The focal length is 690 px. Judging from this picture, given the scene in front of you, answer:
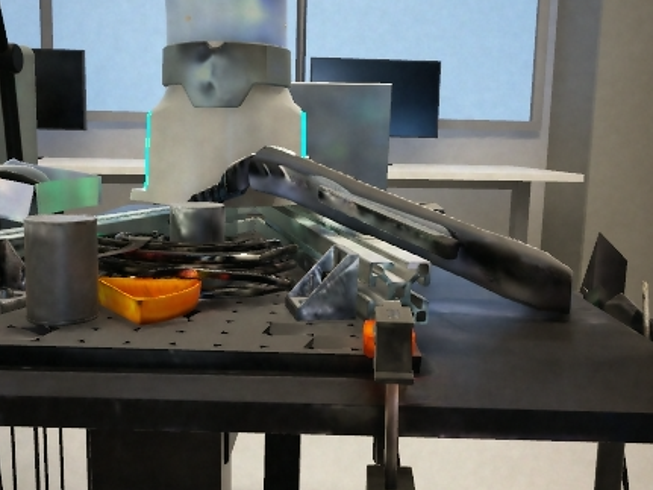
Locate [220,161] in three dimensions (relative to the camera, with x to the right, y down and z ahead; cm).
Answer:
(-9.1, -7.1, 58.6)

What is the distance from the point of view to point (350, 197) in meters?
0.521

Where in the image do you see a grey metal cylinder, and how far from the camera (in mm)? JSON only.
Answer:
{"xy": [55, 246], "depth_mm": 398}

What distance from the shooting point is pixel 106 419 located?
332 mm

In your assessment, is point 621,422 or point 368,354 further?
point 368,354

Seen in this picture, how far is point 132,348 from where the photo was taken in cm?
37.0

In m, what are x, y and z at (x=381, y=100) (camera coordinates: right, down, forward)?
(0.085, -0.224, 1.072)

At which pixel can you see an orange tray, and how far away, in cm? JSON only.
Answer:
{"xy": [150, 301], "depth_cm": 41.0}

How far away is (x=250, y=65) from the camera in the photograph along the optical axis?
582 millimetres

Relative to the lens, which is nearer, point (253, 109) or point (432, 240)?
point (432, 240)

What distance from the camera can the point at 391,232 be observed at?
0.516 metres

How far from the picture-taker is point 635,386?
1.202ft

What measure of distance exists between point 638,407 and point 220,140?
384 millimetres

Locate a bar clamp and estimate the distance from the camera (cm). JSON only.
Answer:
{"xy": [391, 364], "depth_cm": 30.3}

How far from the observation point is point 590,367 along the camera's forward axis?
0.394 m

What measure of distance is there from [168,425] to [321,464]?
1.566 metres

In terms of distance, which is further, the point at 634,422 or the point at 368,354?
the point at 368,354

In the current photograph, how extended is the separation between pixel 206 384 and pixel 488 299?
0.286m

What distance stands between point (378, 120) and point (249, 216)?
0.868ft

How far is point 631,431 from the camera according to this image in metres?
0.331
